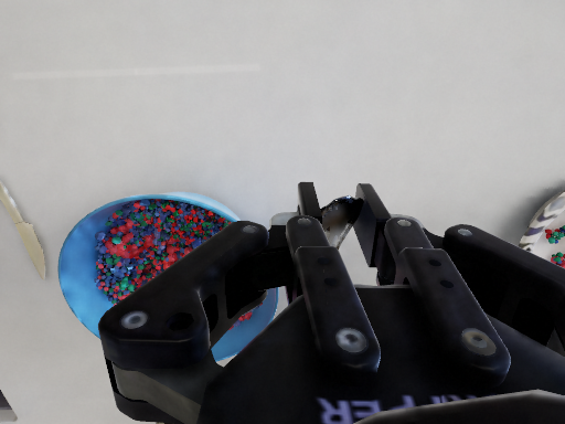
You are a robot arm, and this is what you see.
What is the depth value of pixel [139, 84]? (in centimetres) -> Pixel [139, 84] sits about 28.9 centimetres away.
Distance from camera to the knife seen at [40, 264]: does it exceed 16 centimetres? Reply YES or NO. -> YES.
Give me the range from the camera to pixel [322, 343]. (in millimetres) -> Roughly 73 millimetres.
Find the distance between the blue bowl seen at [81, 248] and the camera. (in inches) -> 11.9 inches, roughly.
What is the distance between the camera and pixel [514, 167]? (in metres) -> Depth: 0.323 metres.
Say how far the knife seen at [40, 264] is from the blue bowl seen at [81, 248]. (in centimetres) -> About 9.9 centimetres apart.
